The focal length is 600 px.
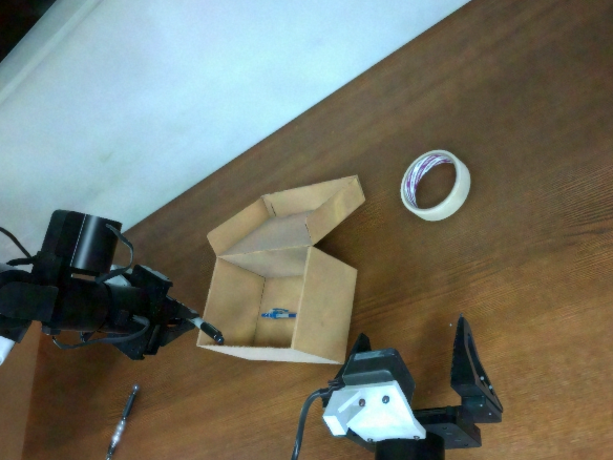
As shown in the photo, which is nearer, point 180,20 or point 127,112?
point 180,20

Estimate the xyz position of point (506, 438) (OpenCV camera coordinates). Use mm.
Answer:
(208, 217, 618)

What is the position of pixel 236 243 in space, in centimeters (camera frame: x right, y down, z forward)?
(-10.7, 2.0, 93.1)

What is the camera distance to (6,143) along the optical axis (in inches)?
41.92

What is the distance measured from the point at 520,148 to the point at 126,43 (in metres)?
0.578

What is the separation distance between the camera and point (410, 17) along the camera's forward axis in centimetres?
89.0

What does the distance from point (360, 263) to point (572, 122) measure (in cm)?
32.6

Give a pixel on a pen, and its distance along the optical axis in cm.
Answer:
(117,438), 107.3 cm

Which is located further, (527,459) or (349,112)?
(349,112)

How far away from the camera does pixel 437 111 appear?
84.0cm

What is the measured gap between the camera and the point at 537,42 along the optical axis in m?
0.764

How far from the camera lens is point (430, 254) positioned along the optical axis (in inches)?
30.04

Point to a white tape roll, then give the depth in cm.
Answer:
(409,179), 80.5 cm

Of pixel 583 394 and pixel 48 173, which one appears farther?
pixel 48 173

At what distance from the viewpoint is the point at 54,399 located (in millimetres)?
1288

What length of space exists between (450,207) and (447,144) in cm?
10.4

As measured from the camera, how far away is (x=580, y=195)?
0.654 meters

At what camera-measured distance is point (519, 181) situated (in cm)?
71.3

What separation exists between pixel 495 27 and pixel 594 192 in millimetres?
300

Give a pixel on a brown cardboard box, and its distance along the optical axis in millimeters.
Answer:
(262, 236), 903 millimeters
